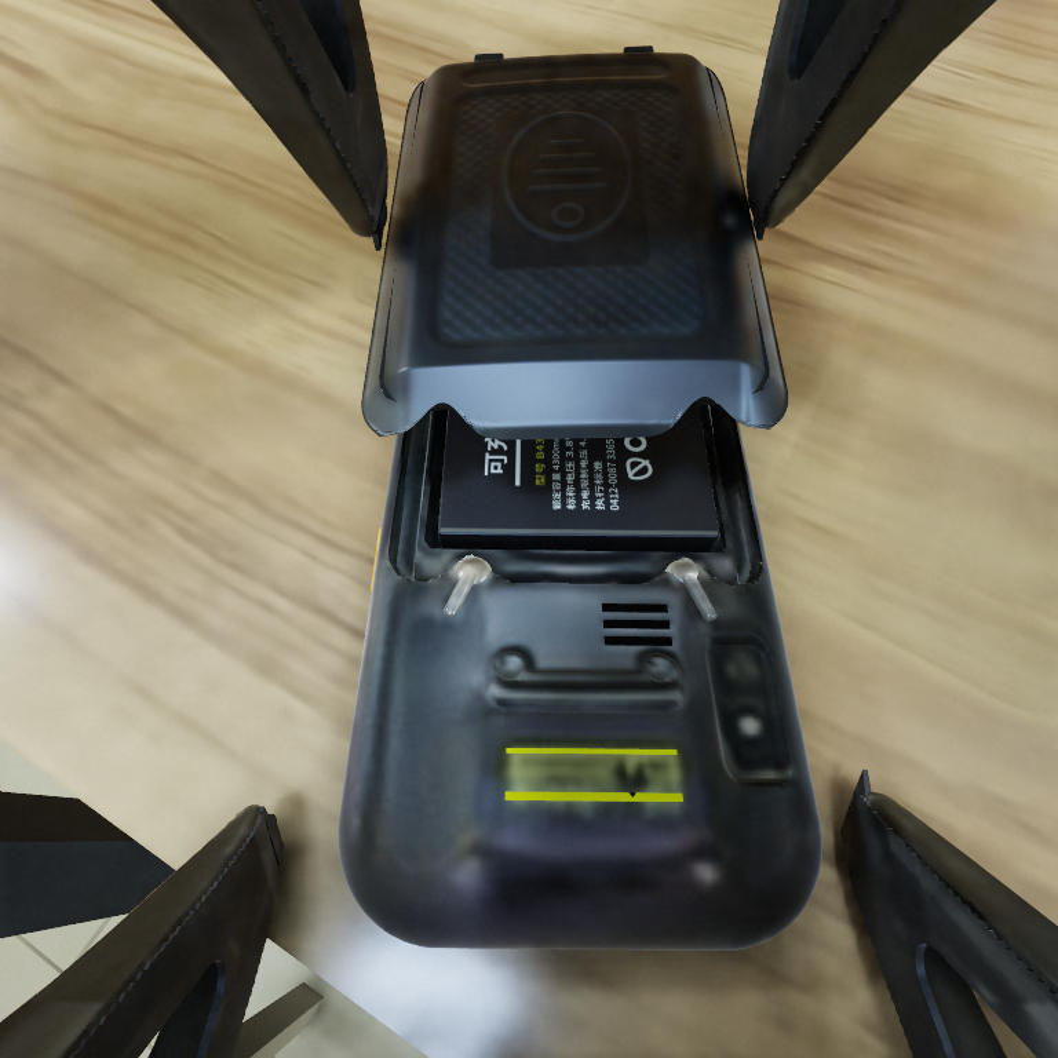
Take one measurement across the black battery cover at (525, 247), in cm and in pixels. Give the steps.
Physical size ≈ 6.0 cm
Endpoints: (384, 254), (754, 236)
Size in pixels = √((754 - 384)² + (254 - 236)²) = 370 px
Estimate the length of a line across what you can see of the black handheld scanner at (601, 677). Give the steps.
Physical size ≈ 6.7 cm
Endpoints: (359, 677), (792, 677)
Size in pixels = 792 - 359 = 433 px
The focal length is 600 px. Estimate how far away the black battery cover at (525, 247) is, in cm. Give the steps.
Depth = focal length · physical size / size in pixels = 600 · 6.0 / 370 = 9.7 cm
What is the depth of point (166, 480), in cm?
13.5
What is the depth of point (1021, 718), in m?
0.114
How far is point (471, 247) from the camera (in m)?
0.093
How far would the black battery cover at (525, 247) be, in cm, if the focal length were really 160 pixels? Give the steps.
Depth = focal length · physical size / size in pixels = 160 · 6.0 / 370 = 2.6 cm
